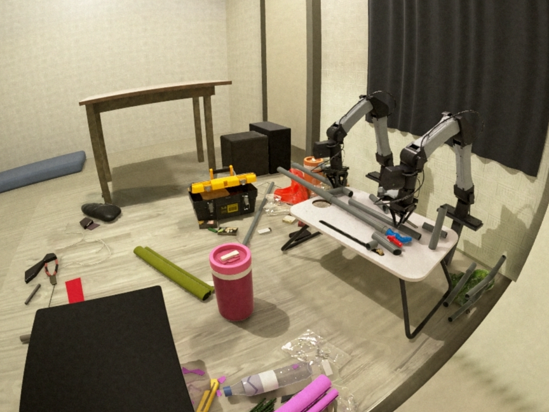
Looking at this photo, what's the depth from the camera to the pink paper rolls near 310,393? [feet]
About 2.1 ft

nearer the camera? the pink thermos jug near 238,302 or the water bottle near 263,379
The water bottle

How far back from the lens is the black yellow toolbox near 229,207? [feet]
About 5.1 ft

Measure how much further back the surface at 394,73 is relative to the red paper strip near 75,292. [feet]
About 1.1 ft

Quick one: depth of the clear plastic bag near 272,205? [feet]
About 5.6 ft

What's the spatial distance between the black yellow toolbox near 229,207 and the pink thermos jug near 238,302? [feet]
About 2.4 ft

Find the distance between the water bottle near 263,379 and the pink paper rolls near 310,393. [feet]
About 0.4 ft

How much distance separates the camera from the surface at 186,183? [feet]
About 6.8 ft

